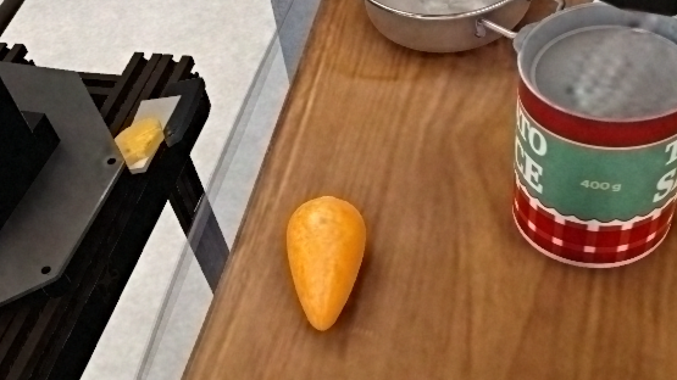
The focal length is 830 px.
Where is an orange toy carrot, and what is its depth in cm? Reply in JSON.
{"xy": [338, 236], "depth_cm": 32.5}
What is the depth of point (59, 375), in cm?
42.9
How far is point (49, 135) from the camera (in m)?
0.444
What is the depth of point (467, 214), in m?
0.361
